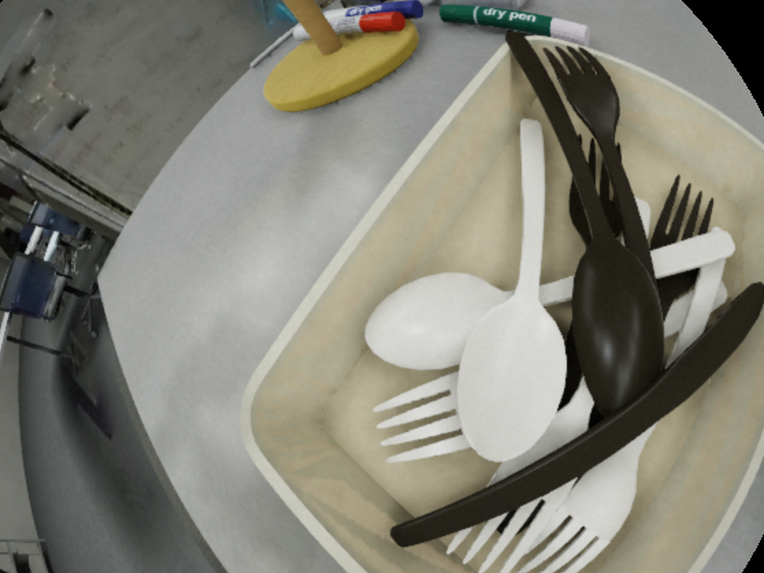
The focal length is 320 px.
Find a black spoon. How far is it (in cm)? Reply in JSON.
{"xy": [614, 358], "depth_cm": 6.6}
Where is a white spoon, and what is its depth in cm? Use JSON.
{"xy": [489, 397], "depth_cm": 8.9}
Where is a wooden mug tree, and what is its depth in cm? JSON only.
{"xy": [299, 75], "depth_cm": 20.6}
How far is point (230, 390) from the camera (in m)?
0.159
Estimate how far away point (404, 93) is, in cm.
16.6
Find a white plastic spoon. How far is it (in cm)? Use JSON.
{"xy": [401, 334], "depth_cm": 10.3}
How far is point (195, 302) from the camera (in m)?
0.194
